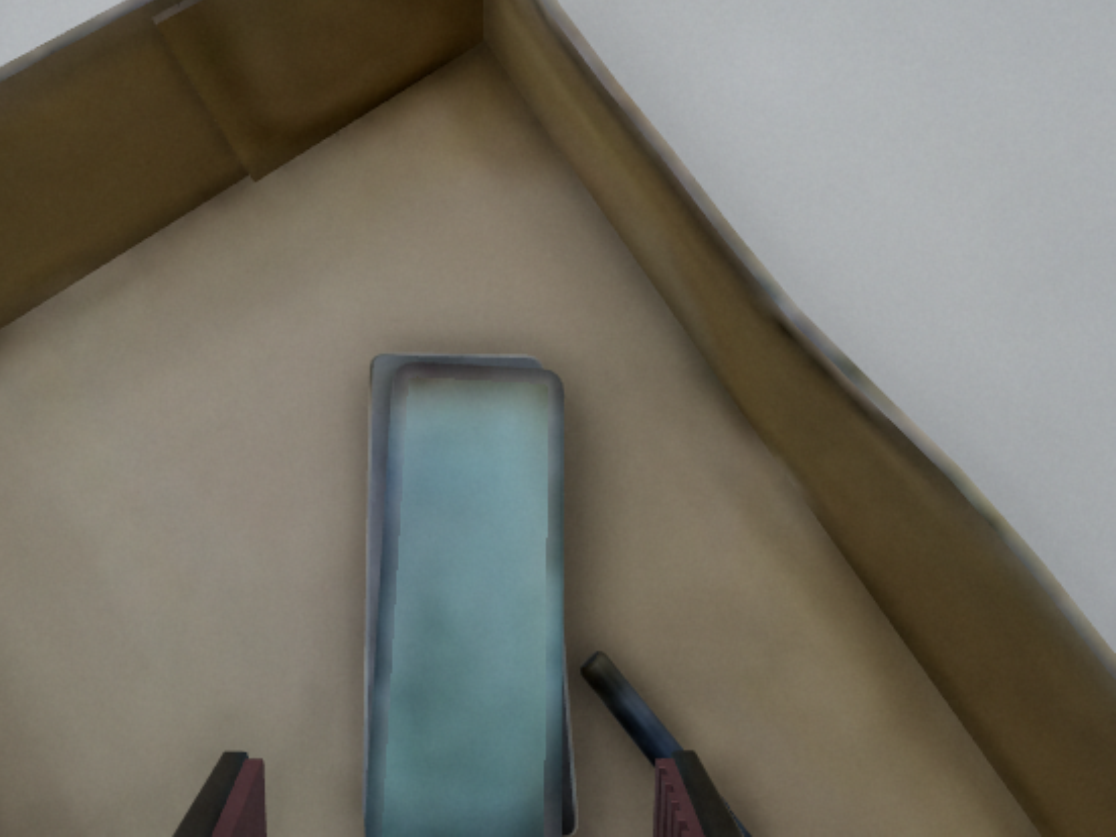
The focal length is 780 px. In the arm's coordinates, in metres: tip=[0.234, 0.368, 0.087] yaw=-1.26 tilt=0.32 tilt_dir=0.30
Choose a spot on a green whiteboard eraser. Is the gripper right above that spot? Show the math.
Green whiteboard eraser: at (441, 567)
Where the gripper would land: (460, 738)
Offset right in the picture ~ -0.004 m
Offset up in the picture ~ 0.035 m
Picture right, in the arm's axes = (cos(yaw), sin(yaw)) = (cos(-1.26), sin(-1.26)) = (0.306, -0.952)
Picture up, in the arm's axes = (-sin(yaw), cos(yaw)) = (0.952, 0.306)
Move = offset right * picture right + offset up * picture up = -0.004 * (0.306, -0.952) + 0.035 * (0.952, 0.306) = (0.032, 0.015) m
Target = tip + move = (0.234, 0.368) + (0.032, 0.015) = (0.266, 0.383) m
Distance to move = sqrt(0.032**2 + 0.015**2) = 0.035 m
Lined up (within 0.02 m)? 0.035 >= 0.02, so no
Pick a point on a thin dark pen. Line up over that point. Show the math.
Thin dark pen: at (635, 726)
Where the gripper would land: (460, 738)
Offset right in the picture ~ 0.042 m
Offset up in the picture ~ -0.004 m
Picture right, in the arm's axes = (cos(yaw), sin(yaw)) = (cos(-1.26), sin(-1.26)) = (0.306, -0.952)
Picture up, in the arm's axes = (-sin(yaw), cos(yaw)) = (0.952, 0.306)
Move = offset right * picture right + offset up * picture up = 0.042 * (0.306, -0.952) + (-0.004) * (0.952, 0.306) = (0.009, -0.041) m
Target = tip + move = (0.234, 0.368) + (0.009, -0.041) = (0.243, 0.327) m
Distance to move = sqrt(0.009**2 + (-0.041)**2) = 0.042 m
Lined up before the move (within 0.02 m)? 0.042 >= 0.02, so no
